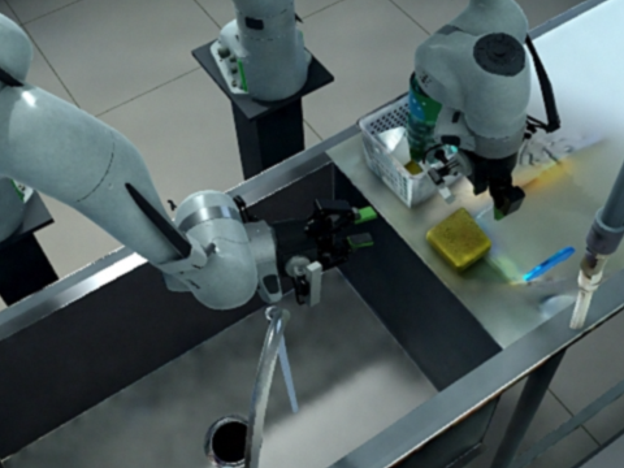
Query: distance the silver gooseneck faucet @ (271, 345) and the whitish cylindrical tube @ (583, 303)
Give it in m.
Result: 0.43 metres.
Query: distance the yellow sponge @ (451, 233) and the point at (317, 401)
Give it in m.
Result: 0.47 metres.
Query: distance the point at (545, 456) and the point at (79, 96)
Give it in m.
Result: 1.98 metres.
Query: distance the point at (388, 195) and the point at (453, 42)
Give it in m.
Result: 0.41 metres.
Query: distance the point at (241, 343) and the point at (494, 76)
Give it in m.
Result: 0.87 metres.
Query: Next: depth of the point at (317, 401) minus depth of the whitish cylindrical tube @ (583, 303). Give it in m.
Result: 0.55 metres.
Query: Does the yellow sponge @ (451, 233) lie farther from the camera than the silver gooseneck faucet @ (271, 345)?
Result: Yes.
